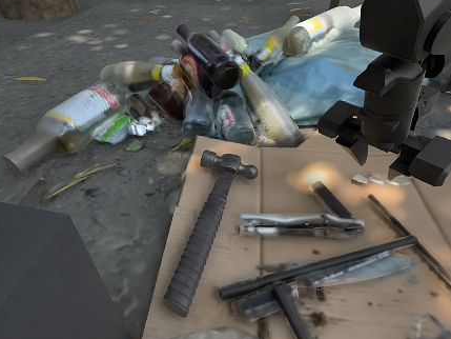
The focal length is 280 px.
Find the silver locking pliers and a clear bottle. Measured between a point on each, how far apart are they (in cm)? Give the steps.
Silver locking pliers: at (250, 221), depth ≈ 45.5 cm
Clear bottle: at (227, 114), depth ≈ 66.2 cm
Offset across the image ≈ 22.8 cm
Depth offset = 66.2 - 45.5 = 20.7 cm
Total distance = sqrt(offset across the image^2 + depth offset^2) = sqrt(22.8^2 + 20.7^2) = 30.8 cm
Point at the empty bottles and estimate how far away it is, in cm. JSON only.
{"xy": [205, 59], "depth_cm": 63.3}
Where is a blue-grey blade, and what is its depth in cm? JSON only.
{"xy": [368, 266], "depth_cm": 40.5}
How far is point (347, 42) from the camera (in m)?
0.73
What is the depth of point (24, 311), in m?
0.17
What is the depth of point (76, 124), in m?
0.64
